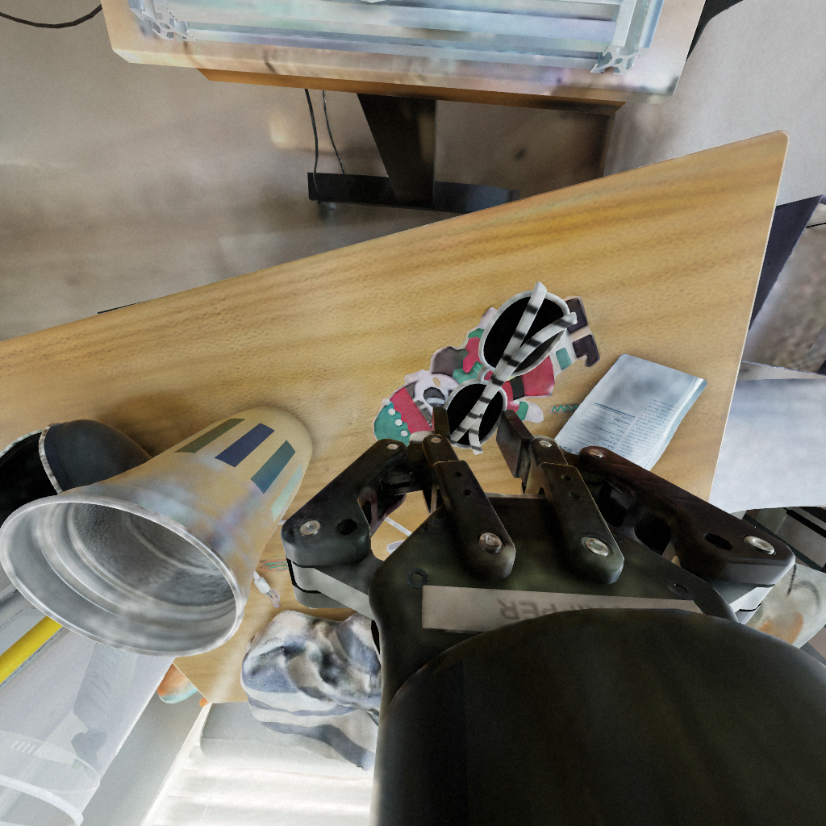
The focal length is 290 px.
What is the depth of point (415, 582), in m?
0.065
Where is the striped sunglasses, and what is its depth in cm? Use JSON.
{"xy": [506, 335], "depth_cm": 13.4}
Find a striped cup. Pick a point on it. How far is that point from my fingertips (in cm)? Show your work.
Where the fingertips would meet: at (472, 422), depth ≈ 16.9 cm
Striped cup: at (204, 525), depth ≈ 11.3 cm
Forward = object depth − fingertip depth = 11.3 − 16.9 = -5.6 cm
Right of the fingertips ≈ -11.6 cm
Down from the fingertips ≈ 3.8 cm
Straight-line distance = √(forward² + right² + down²) = √((-5.6)² + (-11.6)² + 3.8²) = 13.4 cm
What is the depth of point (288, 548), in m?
0.076
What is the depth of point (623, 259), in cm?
16.8
